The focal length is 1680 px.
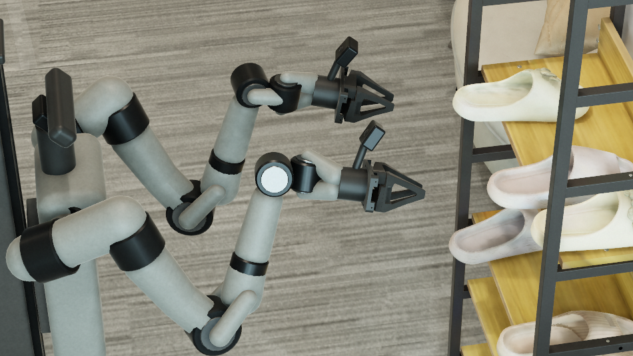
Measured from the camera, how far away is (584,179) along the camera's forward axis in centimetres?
270.9

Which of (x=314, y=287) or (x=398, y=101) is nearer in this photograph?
(x=314, y=287)

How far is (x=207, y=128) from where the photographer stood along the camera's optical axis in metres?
4.494

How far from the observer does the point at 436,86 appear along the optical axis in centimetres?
463.8

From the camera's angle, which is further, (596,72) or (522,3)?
(522,3)

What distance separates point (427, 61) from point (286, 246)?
871 mm

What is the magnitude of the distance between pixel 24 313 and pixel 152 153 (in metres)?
0.362

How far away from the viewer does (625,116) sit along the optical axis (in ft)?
10.246

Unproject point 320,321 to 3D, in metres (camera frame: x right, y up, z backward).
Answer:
(0.010, -0.334, -3.924)

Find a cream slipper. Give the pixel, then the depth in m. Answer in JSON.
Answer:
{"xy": [540, 93], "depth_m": 3.067}

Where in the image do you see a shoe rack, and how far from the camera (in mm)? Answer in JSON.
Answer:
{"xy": [612, 121], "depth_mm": 3109}

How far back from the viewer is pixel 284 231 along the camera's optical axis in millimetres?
4169

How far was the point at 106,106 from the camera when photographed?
2969 millimetres

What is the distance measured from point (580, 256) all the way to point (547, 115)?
370mm

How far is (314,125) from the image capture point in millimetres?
4502

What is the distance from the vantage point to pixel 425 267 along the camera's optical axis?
13.336 feet

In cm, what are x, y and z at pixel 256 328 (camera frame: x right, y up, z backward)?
(-14.0, -34.9, -390.6)

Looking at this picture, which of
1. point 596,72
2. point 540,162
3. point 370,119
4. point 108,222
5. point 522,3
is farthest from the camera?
point 370,119

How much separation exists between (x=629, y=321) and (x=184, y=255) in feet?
4.252
